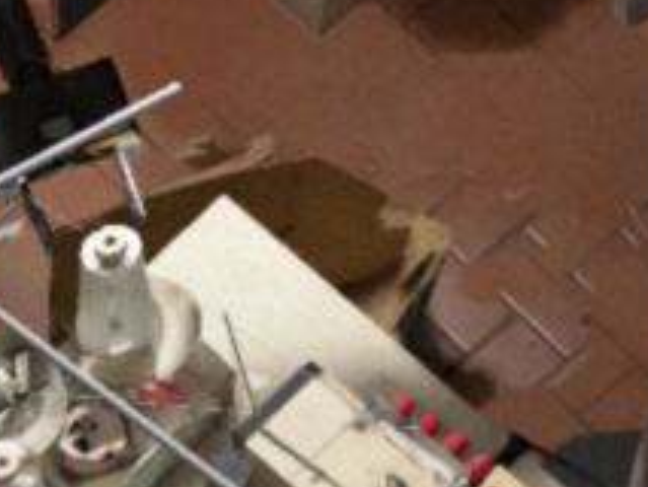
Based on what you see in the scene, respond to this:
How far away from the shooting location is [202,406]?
4.720 m

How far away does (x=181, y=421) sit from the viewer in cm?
471.3

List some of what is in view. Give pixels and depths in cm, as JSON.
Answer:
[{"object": "clear round holder", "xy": [19, 363], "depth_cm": 451.4}, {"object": "thread stand", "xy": [41, 427], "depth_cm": 451.6}, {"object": "white thread cone", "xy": [123, 327], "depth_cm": 450.8}]

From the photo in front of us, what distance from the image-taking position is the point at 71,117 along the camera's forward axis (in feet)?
14.771

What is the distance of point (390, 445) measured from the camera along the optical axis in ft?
14.941

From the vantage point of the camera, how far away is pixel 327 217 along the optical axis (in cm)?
552.3

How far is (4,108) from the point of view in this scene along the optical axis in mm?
4508

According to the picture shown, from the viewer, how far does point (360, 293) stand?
5.638m

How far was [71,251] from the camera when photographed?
5415 millimetres
